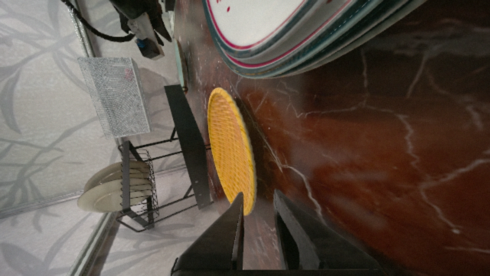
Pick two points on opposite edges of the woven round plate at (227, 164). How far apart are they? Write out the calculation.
Real span: about 15.6 cm
Edge pixels: (218, 87), (246, 215)
Span in pixels = sqrt((246 - 218)^2 + (215 - 87)^2) = 131 px
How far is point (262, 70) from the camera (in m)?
0.071
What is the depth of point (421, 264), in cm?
6.3
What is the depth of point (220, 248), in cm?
5.5
